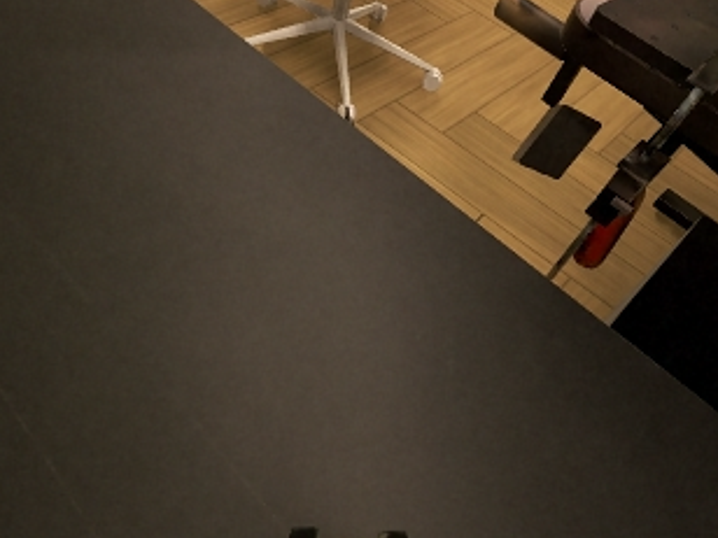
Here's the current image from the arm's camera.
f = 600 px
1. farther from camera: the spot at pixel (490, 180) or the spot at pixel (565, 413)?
the spot at pixel (490, 180)
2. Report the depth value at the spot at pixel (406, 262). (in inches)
15.7 inches
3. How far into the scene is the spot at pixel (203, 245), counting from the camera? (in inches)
14.6 inches
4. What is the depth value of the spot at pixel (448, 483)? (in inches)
12.1 inches
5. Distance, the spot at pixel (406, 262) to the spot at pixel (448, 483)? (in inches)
5.8 inches
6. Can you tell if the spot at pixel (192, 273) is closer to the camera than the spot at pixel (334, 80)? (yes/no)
yes
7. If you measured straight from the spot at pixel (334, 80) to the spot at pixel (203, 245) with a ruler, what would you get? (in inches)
62.3 inches
